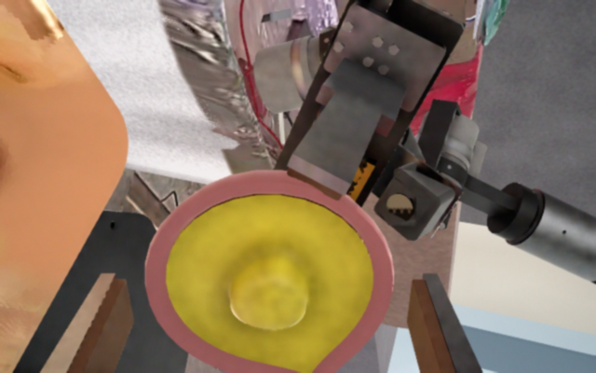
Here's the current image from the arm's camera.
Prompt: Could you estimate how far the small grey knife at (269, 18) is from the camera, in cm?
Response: Close to 76.8cm.

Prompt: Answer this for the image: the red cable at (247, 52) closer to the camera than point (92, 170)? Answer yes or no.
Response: no

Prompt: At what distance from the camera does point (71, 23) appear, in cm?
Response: 60.4cm, roughly.

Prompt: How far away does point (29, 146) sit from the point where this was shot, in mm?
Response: 403mm from the camera.

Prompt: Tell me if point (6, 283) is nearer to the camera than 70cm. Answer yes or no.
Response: yes

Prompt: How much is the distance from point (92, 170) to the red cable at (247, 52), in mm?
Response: Close to 329mm.

